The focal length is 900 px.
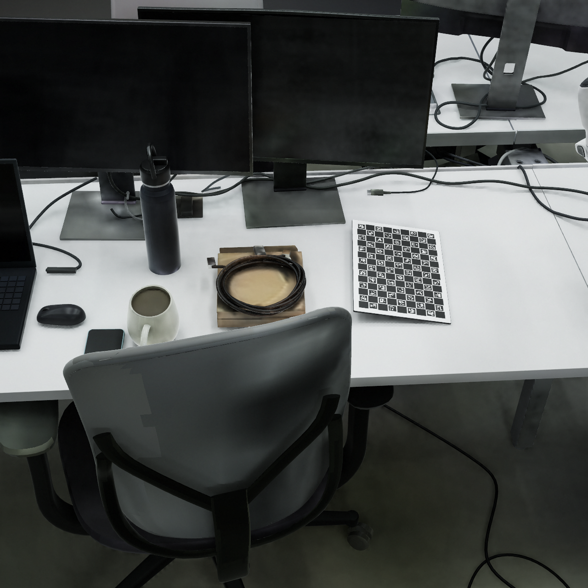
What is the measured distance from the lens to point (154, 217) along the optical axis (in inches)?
71.35

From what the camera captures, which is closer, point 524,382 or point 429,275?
point 429,275

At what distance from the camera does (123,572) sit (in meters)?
2.21

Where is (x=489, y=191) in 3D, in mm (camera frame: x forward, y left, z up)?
(2167, -473, 248)

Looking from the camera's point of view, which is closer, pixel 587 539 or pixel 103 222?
pixel 103 222

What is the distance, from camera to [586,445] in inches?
99.36

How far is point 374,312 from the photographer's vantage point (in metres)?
1.81

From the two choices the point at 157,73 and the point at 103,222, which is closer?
the point at 157,73

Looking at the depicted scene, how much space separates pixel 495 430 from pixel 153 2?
5.502ft

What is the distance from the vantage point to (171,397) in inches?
56.56

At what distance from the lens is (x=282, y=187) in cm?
214.0

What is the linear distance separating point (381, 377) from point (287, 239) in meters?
0.45

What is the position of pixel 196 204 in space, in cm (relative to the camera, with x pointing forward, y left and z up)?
(210.1, 22.9, 21.0)

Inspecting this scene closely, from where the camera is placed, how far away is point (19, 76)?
179.2 cm

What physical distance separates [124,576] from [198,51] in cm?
127.2

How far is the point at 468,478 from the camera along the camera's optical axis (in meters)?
2.43

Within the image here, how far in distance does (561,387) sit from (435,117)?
35.87 inches
